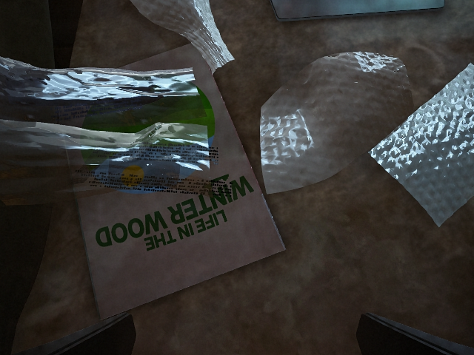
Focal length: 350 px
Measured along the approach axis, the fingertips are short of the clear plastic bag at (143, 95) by 0.196 meters.
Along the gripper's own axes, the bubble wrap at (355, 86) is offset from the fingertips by 0.089 meters to the right, 0.023 meters up and 0.196 meters forward.
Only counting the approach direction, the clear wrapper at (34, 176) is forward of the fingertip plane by 0.134 meters.
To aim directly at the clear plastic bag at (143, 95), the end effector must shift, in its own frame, up.
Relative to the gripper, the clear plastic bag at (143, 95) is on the left.
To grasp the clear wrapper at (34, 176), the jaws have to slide left.
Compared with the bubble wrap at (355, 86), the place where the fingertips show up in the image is lower.
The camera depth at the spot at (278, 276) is 0.273 meters.
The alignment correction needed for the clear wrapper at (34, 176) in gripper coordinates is 0.143 meters to the left and 0.022 meters down.
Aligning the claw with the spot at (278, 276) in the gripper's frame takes 0.029 meters to the right and 0.105 meters down.
